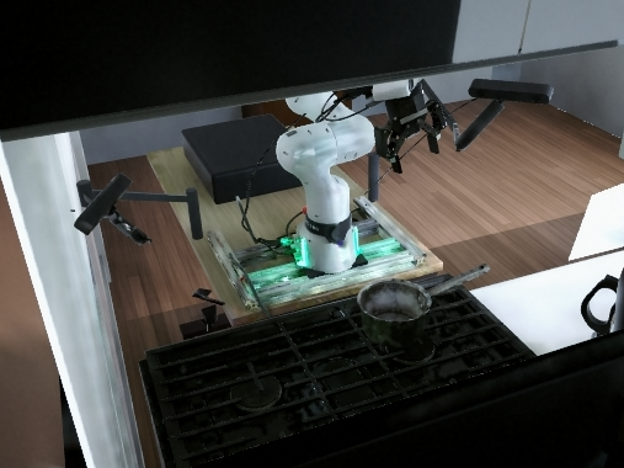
How far is the silver pot near 384,304 from where the picture was taken? Answer: 1.52 m, roughly.
The spot at pixel 524,407 further away than the spot at pixel 495,113? Answer: nope
Can you tell how far the stove grate near 524,352 is from the camera? Answer: Depth: 1.40 m.
Which one is deeper in the image, the spot at pixel 337,370 or the spot at pixel 209,165? Answer: The spot at pixel 209,165 is further away.
Please report the distance between the lens and the spot at pixel 480,383. Answer: The depth is 0.97 m.
Quick one: depth of the spot at pixel 329,230? Answer: It's roughly 1.71 m from the lens.
